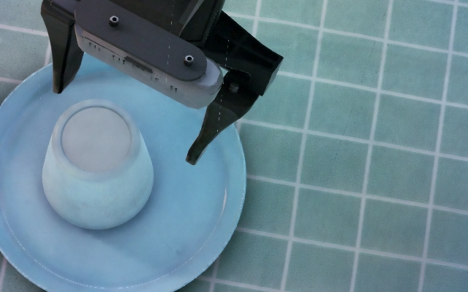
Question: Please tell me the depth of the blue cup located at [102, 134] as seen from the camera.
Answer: ~1.097 m

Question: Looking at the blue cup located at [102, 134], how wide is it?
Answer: ~0.072 m

